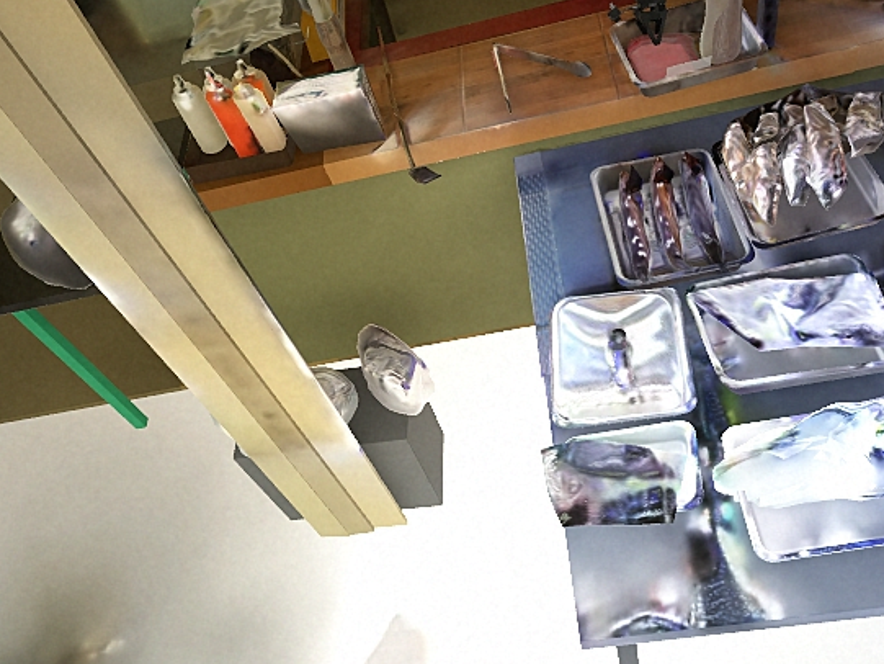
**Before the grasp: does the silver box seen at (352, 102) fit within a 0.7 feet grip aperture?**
No.

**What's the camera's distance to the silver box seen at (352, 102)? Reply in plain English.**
Approximately 6.5 feet.

